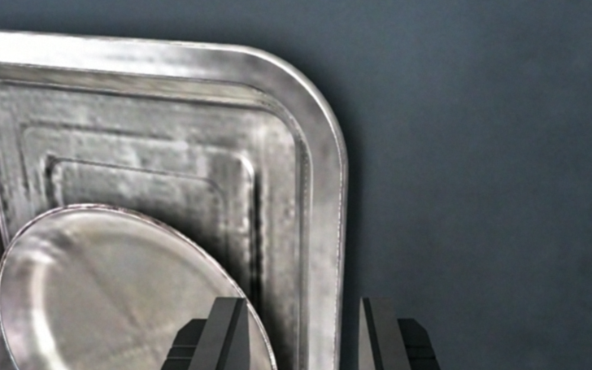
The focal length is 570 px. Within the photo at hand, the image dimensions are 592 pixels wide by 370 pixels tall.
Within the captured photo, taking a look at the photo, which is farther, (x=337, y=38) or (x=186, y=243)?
(x=186, y=243)

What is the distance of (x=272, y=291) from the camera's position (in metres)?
0.215

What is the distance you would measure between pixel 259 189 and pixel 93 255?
0.279ft

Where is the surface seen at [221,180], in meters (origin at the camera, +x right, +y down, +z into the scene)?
(-0.027, -0.001, 0.207)

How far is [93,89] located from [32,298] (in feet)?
0.348

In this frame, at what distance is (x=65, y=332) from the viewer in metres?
0.261

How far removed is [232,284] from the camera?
203 mm

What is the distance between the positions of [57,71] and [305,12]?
0.087 metres

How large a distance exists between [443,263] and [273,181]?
6.5 cm

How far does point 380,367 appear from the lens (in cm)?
10.3

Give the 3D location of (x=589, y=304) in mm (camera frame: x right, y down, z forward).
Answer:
(94, 38, 176)

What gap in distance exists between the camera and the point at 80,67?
18.9cm

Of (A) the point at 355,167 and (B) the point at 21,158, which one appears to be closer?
(A) the point at 355,167

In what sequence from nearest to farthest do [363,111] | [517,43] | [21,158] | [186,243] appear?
[517,43]
[363,111]
[186,243]
[21,158]

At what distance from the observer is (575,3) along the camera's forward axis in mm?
152

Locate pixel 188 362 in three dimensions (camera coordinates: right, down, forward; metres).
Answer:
(-0.022, 0.035, 0.113)

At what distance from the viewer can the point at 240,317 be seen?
12.3 centimetres

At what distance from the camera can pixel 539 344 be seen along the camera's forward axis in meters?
0.186

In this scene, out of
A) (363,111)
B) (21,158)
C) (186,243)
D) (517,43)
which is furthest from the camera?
(21,158)

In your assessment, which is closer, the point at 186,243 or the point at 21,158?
the point at 186,243

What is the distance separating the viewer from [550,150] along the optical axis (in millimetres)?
166

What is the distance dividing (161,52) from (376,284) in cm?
10.6
